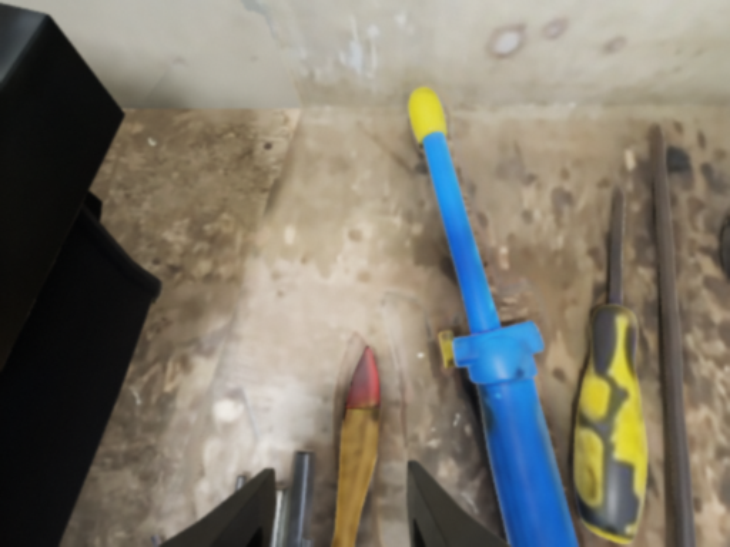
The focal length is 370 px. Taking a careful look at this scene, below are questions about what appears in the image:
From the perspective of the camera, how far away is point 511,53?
0.20 meters

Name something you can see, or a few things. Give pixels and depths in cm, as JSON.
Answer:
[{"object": "blue solder sucker", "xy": [494, 353], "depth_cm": 16.0}, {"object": "yellow handled brush", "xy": [360, 472], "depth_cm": 16.1}]

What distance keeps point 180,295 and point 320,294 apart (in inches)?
3.04

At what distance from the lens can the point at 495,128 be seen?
9.06 inches

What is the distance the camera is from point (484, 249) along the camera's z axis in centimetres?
20.4

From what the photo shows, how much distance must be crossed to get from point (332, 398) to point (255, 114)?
183 mm

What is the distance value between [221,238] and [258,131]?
2.97 inches

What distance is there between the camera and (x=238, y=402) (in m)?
0.18

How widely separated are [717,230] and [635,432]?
5.36 inches

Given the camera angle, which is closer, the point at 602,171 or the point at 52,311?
the point at 52,311

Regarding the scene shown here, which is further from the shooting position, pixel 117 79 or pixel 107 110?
pixel 117 79

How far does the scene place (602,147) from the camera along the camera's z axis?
0.22m

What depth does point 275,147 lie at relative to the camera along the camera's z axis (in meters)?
0.23

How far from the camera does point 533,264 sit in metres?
0.20

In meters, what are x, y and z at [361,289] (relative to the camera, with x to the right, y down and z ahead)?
(-0.002, 0.009, 0.200)

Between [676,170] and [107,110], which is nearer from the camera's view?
[107,110]

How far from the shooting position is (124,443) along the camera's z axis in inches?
7.05

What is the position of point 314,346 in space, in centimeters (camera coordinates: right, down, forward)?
(-2.6, 3.8, 19.1)
